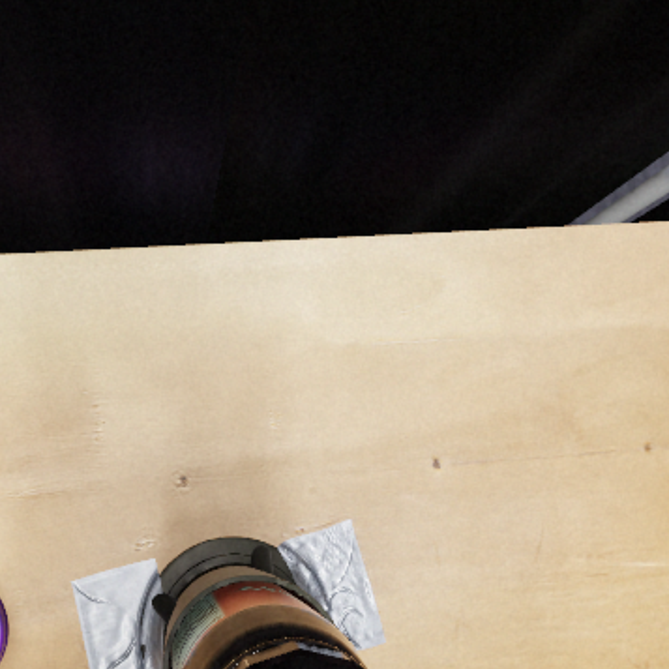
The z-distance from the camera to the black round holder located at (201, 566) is 0.230 metres.
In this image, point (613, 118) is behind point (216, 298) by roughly 0.443 metres.
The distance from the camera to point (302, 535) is 0.263 metres.
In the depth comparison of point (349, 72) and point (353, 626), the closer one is point (353, 626).
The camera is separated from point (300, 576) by 0.249 metres.
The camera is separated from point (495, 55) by 0.608 metres.
